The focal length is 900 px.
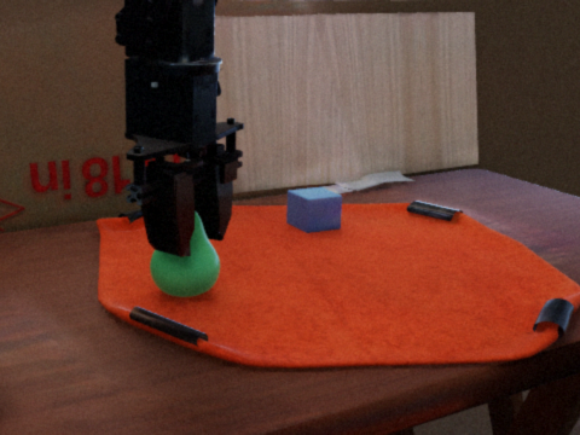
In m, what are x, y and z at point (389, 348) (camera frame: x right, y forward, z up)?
(0.052, 0.474, -0.068)

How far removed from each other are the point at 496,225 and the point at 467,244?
0.07m

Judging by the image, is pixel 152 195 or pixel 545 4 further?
pixel 545 4

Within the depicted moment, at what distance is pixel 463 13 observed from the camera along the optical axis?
880 mm

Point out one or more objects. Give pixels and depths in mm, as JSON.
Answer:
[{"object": "blue cube block", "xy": [307, 210], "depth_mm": 660}, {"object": "orange cloth", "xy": [293, 277], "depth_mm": 573}]

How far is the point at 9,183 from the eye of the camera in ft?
2.14

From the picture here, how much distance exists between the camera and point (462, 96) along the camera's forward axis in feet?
2.92

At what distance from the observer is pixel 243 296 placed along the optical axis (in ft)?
1.76

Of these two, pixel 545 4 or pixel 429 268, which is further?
pixel 545 4

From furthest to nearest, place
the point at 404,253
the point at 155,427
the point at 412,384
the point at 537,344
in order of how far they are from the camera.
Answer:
the point at 404,253, the point at 537,344, the point at 412,384, the point at 155,427

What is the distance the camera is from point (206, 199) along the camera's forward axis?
0.53m

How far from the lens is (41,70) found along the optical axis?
65.8cm

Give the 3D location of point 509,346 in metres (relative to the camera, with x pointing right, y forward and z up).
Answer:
(0.116, 0.482, -0.068)

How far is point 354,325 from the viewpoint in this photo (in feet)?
1.65

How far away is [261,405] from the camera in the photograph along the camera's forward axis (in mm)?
413

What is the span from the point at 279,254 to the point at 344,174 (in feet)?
0.72

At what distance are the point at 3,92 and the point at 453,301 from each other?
0.35 metres

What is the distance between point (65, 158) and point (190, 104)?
0.22 m
